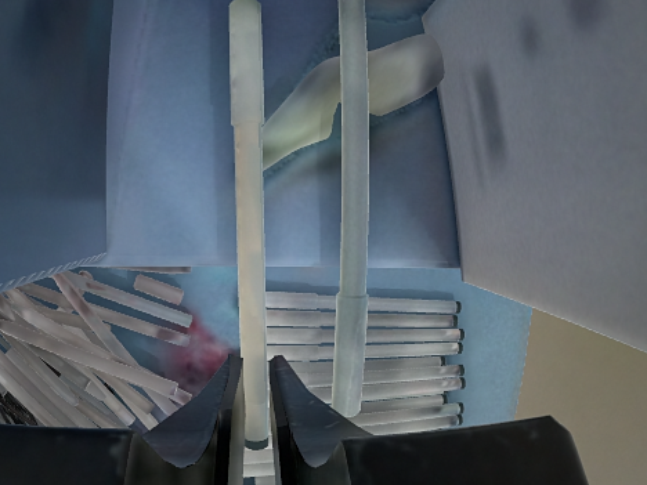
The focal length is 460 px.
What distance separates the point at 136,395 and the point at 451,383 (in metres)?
0.210

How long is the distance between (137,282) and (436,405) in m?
0.221

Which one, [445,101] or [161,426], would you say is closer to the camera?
[161,426]

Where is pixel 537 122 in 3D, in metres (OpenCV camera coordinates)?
(0.049, -0.028, 0.094)

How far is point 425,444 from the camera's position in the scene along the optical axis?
0.031 metres

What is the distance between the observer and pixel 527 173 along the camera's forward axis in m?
0.103

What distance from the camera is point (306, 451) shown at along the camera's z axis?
0.212ft

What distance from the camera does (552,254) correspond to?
96mm

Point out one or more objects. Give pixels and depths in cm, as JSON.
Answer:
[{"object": "finished pen", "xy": [256, 375], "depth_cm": 13.6}]

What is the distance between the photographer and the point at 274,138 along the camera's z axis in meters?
0.138

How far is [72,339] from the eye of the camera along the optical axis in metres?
0.238

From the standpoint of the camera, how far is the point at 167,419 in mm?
82

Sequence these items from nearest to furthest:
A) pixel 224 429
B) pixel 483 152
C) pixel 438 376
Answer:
pixel 224 429 → pixel 483 152 → pixel 438 376

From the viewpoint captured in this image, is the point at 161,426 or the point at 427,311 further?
the point at 427,311

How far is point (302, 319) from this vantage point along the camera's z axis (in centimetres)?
28.4

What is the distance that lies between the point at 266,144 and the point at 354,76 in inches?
1.35

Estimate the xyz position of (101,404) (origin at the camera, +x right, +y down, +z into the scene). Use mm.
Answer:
(-150, 110, 270)
